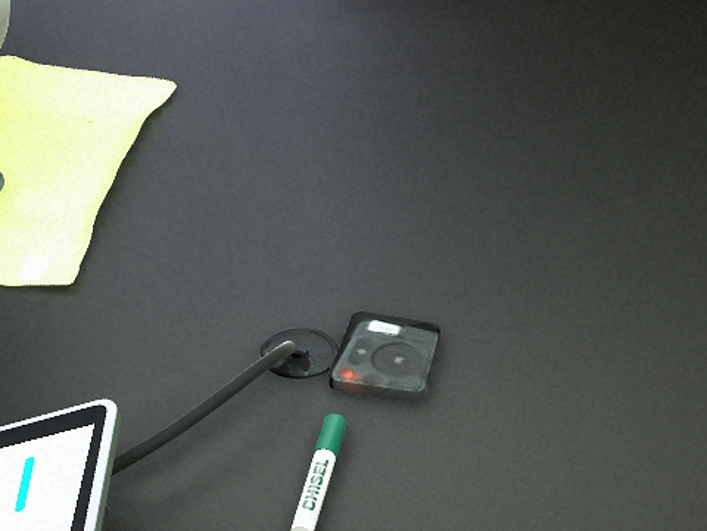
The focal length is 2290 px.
Question: Give me the direct distance from pixel <395, 127> to the green marker at <317, 484>. I need it in m.
Answer: 0.48 m

Question: Give me the direct distance from the black cable at <148, 447> to pixel <153, 483>. I need it in m.
Answer: 0.04 m

Question: Give me the direct distance from pixel <670, 207> to pixel <84, 202>. I need it in m.
Answer: 0.49 m

Question: Give me the direct distance from pixel <97, 24> to pixel <682, 350>. I need it in m.
Answer: 0.70 m

Question: Range to the green marker at <317, 484>? I need it in m.
Answer: 1.63 m

Question: Depth reading at the black cable at <148, 447>? I need it in m.
Answer: 1.63 m

Question: Along the viewing direction, how far away is pixel <153, 483>? I need it in m.
Answer: 1.66 m

Question: Depth to pixel <22, 309>, please. I need it in m.
Answer: 1.82 m

